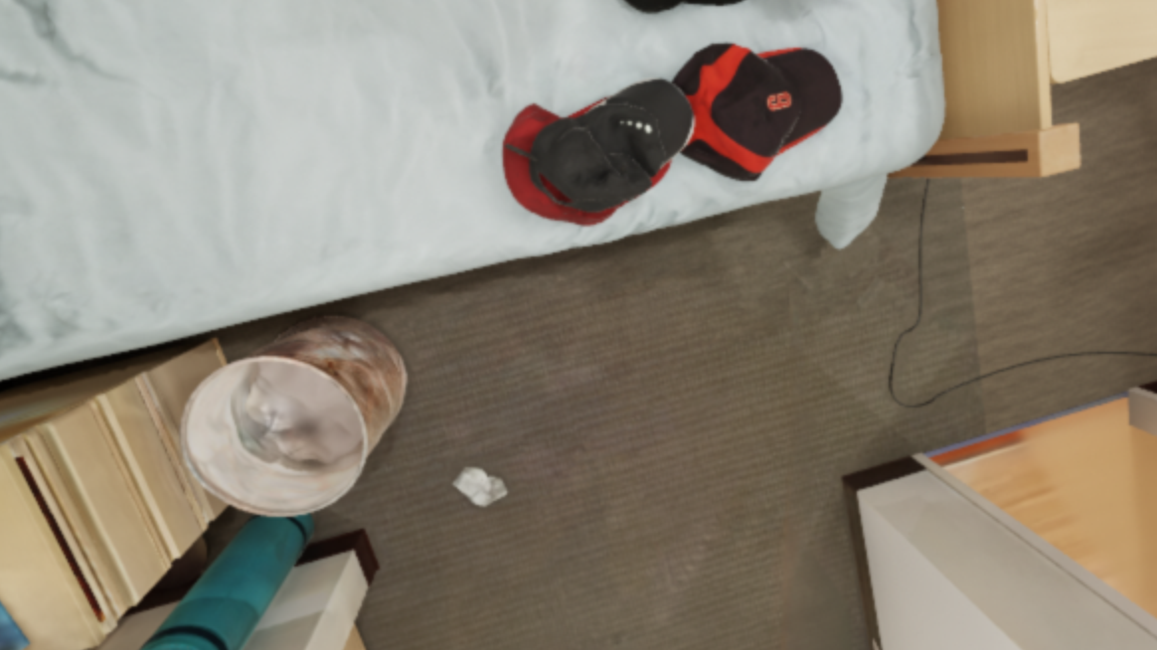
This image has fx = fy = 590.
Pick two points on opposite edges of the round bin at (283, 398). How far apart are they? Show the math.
True size: about 39.0 cm
Edge pixels: (257, 347), (342, 494)
Apparent size = sqrt((342 - 257)^2 + (494 - 347)^2) = 170 px
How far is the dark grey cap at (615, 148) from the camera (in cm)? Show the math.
True size: about 26.7 cm
Edge pixels: (537, 187), (693, 111)
Apparent size = sqrt((693 - 537)^2 + (187 - 111)^2) = 174 px
Depth = focal length * true size / apparent size = 590 * 26.7 / 174 = 90.5 cm
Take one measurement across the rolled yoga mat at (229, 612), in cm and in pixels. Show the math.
True size: about 17.9 cm
Edge pixels: (194, 584), (252, 632)
Apparent size = sqrt((252 - 194)^2 + (632 - 584)^2) = 75 px
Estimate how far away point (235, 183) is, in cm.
86.7
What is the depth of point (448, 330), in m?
1.749
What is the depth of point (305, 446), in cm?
156.2
